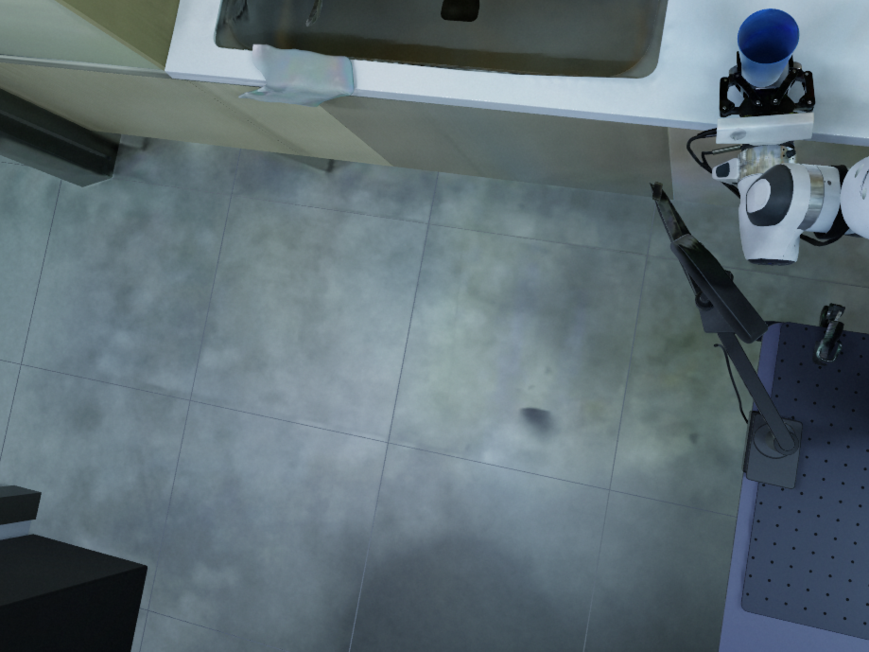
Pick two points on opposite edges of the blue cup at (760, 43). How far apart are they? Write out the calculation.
True size: about 8.6 cm
Edge pixels: (738, 31), (788, 59)
Size in the image = sqrt((788 - 738)^2 + (59 - 31)^2) = 57 px
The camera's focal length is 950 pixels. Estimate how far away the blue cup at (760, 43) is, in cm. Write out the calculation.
Depth = focal length * true size / size in the image = 950 * 8.6 / 57 = 143.3 cm
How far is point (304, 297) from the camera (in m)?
2.66
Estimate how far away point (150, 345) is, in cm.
277.7
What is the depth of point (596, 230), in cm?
245.5
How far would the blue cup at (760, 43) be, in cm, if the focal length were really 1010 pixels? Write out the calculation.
Depth = focal length * true size / size in the image = 1010 * 8.6 / 57 = 152.4 cm
